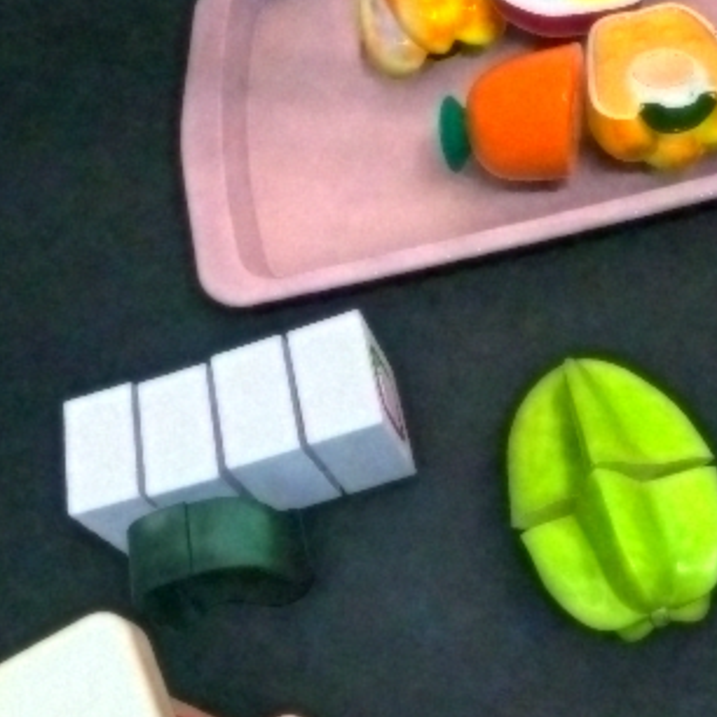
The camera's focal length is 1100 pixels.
Q: I want to know how far the green toy fruit at (624, 523) is from the camera.
A: 0.241 m
Q: Is the dark green curved band at (212, 558) located more distant from the camera compared to the orange toy food at (633, 73)? Yes or no?
A: no
Q: Determine whether the point at (15, 169) is positioned farther from the camera than the point at (455, 673). Yes or no?
A: yes
Q: Camera distance of the point at (601, 404)?
A: 0.270 m
Q: How far is the point at (397, 205) from where the picture was taken?
A: 0.360 m
Q: distance the green toy fruit at (624, 523) and the orange toy food at (633, 73)
A: 0.151 m
Q: Need depth of the point at (404, 324) from the camera.
A: 0.340 m
Q: how far away is the point at (390, 575) from the camera in this shot
A: 0.301 m
